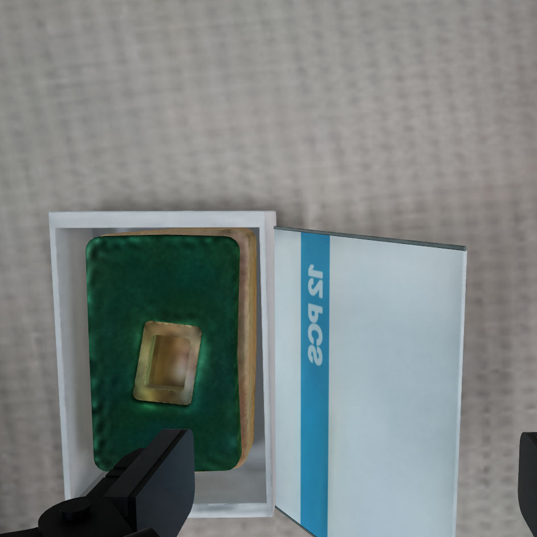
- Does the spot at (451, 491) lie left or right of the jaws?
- The side of the gripper that the spot at (451, 491) is on is the right.
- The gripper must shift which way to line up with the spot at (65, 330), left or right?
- Measured against the claw, the spot at (65, 330) lies left.
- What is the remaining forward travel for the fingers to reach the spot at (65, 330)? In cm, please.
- To be level with the spot at (65, 330), the gripper must still advance 8.8 centimetres.
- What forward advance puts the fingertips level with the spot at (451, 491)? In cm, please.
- The approach-axis offset between the TCP and the spot at (451, 491) is 1.4 centimetres.
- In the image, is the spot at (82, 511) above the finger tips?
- No.
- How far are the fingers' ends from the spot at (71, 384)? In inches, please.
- The separation between the fingertips and the spot at (71, 384) measures 6.1 inches.
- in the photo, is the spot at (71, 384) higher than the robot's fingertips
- Yes.
